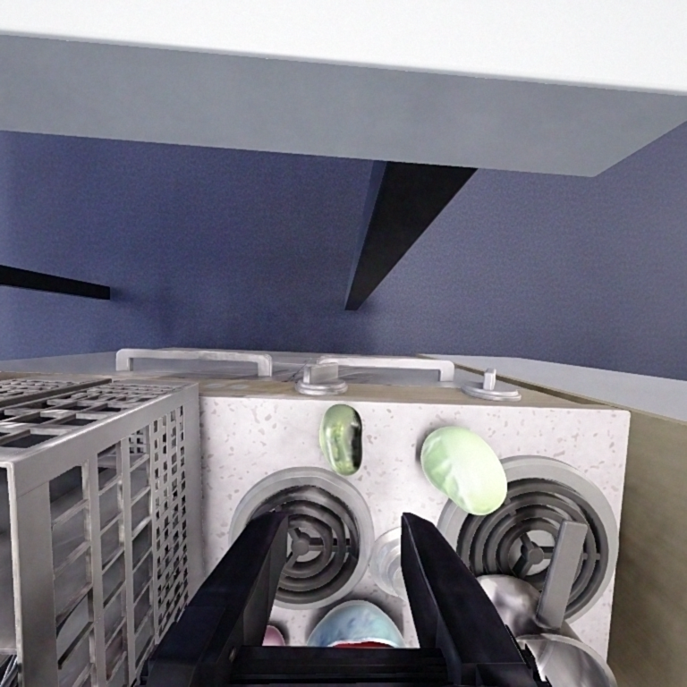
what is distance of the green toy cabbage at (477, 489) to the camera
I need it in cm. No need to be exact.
Approximately 15 cm

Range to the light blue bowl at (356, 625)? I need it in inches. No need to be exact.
Approximately 7 in

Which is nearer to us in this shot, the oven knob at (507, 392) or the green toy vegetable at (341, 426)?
The green toy vegetable

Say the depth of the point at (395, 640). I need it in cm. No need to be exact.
Approximately 17 cm

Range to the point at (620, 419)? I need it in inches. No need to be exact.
Approximately 8 in

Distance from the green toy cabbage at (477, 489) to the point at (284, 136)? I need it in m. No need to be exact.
Approximately 0.20 m

